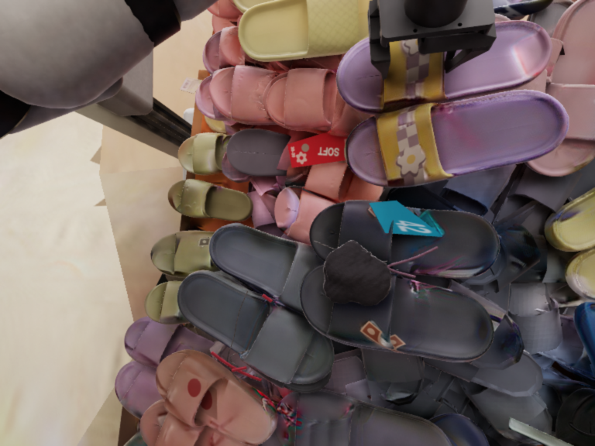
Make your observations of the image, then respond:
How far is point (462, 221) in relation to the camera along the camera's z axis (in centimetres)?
43.4

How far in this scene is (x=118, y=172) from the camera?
66.88 inches

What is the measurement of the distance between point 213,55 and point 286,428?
2.444 feet

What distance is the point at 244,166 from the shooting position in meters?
0.672

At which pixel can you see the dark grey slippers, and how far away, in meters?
[242, 317], 0.520 meters

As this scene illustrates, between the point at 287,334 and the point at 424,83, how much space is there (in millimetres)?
390

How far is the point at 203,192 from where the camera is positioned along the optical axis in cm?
72.7

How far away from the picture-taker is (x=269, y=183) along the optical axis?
709mm

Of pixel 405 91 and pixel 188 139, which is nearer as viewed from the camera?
pixel 405 91

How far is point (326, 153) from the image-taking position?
22.15 inches

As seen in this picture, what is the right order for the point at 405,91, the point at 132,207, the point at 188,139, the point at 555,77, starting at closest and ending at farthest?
the point at 405,91 → the point at 555,77 → the point at 188,139 → the point at 132,207

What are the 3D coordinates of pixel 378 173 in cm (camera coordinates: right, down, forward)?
(11.4, -7.1, 45.1)

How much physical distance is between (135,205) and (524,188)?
5.507 feet

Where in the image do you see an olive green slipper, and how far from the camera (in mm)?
[210, 197], 759 mm

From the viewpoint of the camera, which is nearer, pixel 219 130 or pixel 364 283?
pixel 364 283

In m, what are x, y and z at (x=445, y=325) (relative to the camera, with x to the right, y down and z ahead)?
(0.198, 0.137, 0.425)

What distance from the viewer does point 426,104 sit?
1.296 feet

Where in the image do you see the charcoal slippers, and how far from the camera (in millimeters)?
(438,310), 436 millimeters

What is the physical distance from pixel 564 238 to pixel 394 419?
1.385 ft

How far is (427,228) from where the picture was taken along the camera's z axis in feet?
1.443
